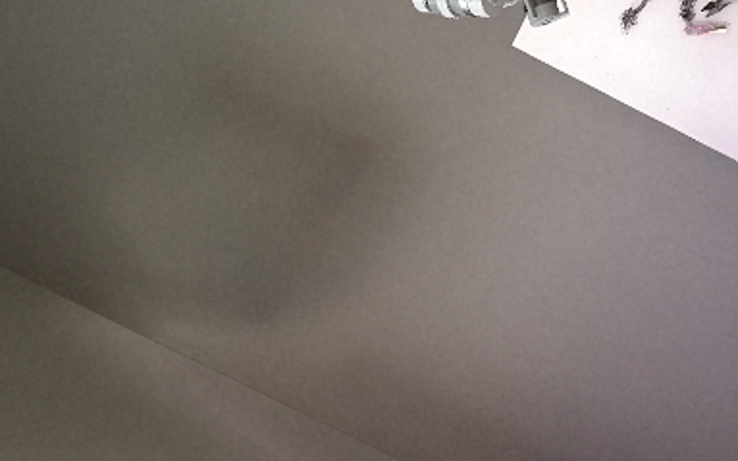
estimated depth of the surface at (x=519, y=251)	3.76 m
the surface at (x=546, y=151) depth (from camera)	3.70 m
distance from camera to the surface at (x=490, y=189)	3.75 m
the surface at (x=505, y=56) to the surface at (x=415, y=20) dist	0.30 m
point-to-point distance the surface at (x=586, y=419)–the surface at (x=490, y=189)	0.77 m
distance from the surface at (x=546, y=151) to the surface at (x=519, y=251)	0.32 m
depth at the surface at (x=415, y=20)	3.73 m
